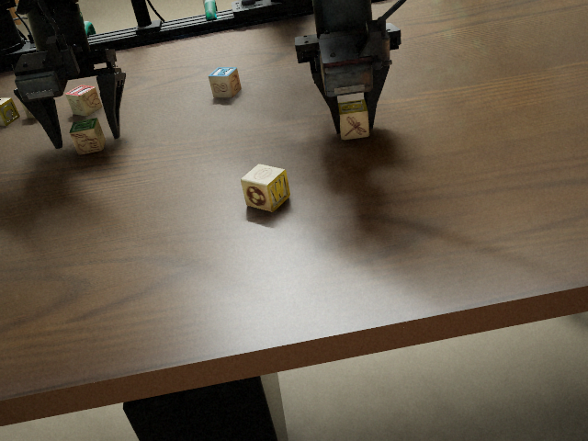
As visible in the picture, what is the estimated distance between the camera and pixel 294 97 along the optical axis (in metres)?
0.726

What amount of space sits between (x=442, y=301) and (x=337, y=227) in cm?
12.2

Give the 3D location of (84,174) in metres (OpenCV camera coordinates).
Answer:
(-0.232, -0.052, 0.642)

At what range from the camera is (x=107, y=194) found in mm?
598

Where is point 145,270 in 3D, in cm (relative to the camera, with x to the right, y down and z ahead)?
(-12.4, 4.2, 48.5)

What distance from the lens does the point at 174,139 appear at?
0.681 m

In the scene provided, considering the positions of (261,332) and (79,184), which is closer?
(261,332)

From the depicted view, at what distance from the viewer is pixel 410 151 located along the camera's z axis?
579 millimetres

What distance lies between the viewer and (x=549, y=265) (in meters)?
0.419

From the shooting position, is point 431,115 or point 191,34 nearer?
point 431,115

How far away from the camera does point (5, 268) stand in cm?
51.7

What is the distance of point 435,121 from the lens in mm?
621

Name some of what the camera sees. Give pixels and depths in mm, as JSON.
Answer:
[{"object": "cube", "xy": [358, 109], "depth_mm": 605}]

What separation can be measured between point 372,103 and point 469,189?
145 mm

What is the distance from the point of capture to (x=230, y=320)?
1.385ft

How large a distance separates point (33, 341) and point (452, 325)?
0.308 m

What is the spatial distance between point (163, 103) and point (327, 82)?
338mm

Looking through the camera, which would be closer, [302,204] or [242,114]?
[302,204]
